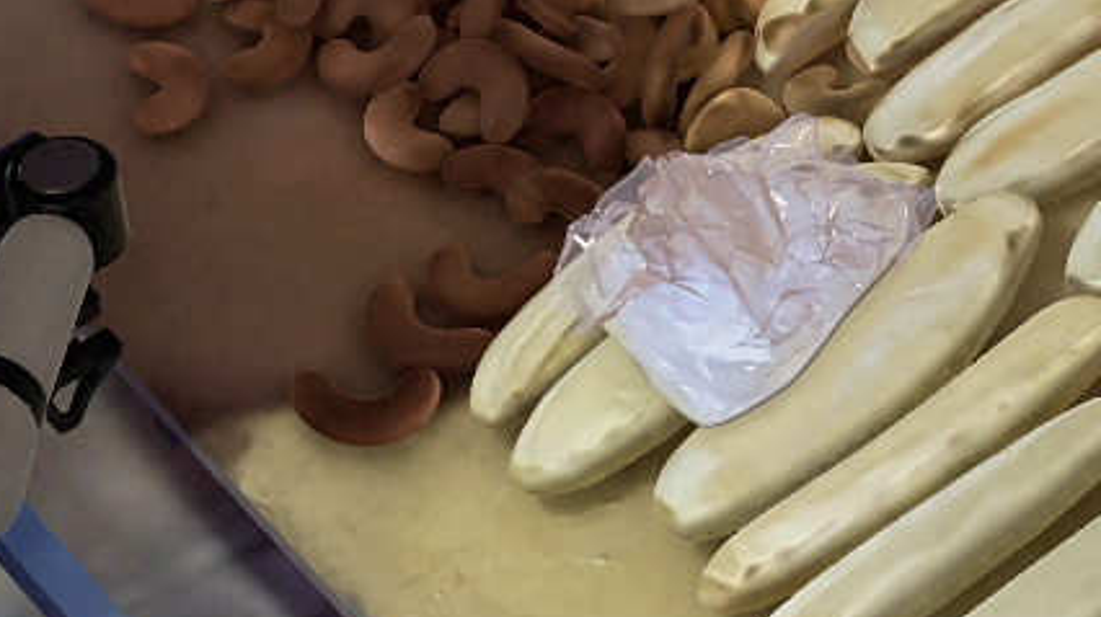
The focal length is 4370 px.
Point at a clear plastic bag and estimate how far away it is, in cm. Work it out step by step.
Position in the image: (706, 218)
Opposite edges: (667, 154), (821, 325)
Size in pixels = sqrt((821 - 667)**2 + (325 - 154)**2) = 230 px
True size ~ 14.9 cm
Distance = focal length * true size / size in pixels = 4370 * 14.9 / 230 = 283.1 cm
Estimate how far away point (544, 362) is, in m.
2.81
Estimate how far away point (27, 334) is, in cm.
235.8
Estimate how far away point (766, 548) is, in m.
2.70
